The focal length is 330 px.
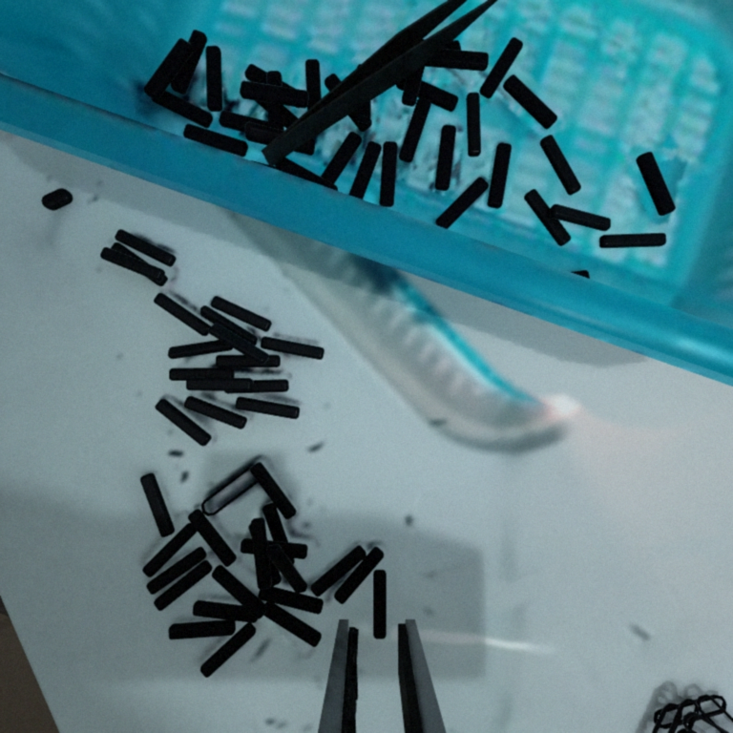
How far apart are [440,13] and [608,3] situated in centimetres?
8.0

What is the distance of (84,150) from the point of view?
0.251 feet

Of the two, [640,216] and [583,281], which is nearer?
[583,281]

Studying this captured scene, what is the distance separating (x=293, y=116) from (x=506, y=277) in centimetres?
11.9

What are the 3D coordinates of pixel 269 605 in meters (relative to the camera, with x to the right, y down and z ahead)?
(-0.038, 0.094, 0.132)

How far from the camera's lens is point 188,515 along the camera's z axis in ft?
0.437

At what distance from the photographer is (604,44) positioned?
140 millimetres

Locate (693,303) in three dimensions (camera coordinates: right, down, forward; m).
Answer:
(0.132, -0.026, 0.134)

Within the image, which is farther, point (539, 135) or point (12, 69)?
point (539, 135)

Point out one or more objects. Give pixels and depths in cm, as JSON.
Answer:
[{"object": "black tweezers", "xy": [390, 64], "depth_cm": 12.0}, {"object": "black rod", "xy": [379, 628], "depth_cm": 13.1}]

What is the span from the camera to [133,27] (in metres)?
0.128

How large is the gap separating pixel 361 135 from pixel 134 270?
0.353 ft

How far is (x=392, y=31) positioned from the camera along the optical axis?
0.461 ft

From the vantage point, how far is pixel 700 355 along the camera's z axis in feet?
0.243

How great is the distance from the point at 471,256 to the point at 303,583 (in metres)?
0.132

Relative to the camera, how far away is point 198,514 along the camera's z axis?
13.3 centimetres

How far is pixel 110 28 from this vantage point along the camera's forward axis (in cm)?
12.2
